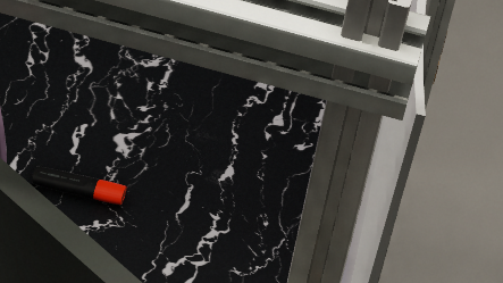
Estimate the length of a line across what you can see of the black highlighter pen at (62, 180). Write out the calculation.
True span: about 7.3 cm
Endpoints: (33, 174), (95, 188)
Apparent span = sqrt((95 - 33)^2 + (188 - 174)^2) = 64 px
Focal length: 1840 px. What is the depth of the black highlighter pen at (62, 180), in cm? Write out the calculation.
Depth = focal length * true span / apparent span = 1840 * 7.3 / 64 = 209.9 cm
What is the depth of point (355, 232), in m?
1.453
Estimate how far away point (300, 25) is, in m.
0.912
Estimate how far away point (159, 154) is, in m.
2.159
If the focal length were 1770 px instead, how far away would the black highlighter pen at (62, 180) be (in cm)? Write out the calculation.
Depth = focal length * true span / apparent span = 1770 * 7.3 / 64 = 201.9 cm
